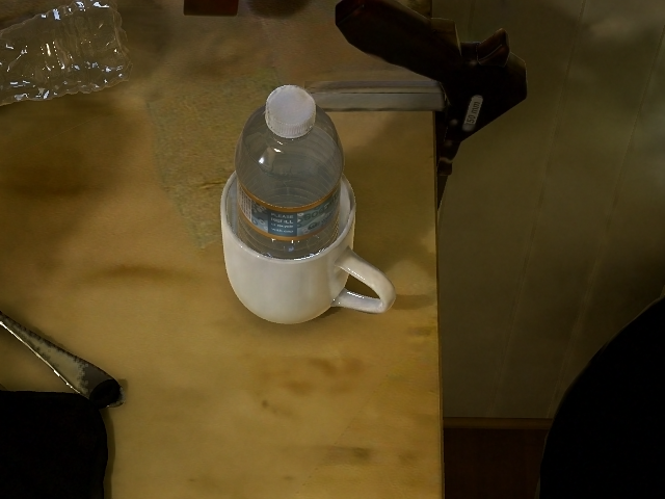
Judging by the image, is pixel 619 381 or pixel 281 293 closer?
pixel 281 293

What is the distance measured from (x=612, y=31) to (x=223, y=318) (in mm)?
497

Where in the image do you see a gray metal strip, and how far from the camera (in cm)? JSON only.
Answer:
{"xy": [380, 99], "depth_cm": 127.7}

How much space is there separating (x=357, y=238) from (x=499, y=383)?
892 mm

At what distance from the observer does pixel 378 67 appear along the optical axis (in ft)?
4.261

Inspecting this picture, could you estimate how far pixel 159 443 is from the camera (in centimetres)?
114.9

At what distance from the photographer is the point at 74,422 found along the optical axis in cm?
114.3

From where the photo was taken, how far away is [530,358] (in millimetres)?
2034

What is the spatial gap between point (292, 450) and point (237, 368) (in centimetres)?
6.7

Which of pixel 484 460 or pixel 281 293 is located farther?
pixel 484 460

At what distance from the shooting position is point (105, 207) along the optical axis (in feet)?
4.050

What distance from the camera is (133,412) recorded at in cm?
115.9

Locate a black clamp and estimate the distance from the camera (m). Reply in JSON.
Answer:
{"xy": [402, 30], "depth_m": 1.197}

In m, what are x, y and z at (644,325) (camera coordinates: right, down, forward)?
(0.304, 0.074, 1.788)

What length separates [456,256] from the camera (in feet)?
6.036

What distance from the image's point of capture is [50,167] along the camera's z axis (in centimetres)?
124.9

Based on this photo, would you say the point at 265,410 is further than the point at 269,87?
No

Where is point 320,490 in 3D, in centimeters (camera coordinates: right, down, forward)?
(-0.7, 14.9, 113.6)

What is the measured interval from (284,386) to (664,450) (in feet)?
2.473
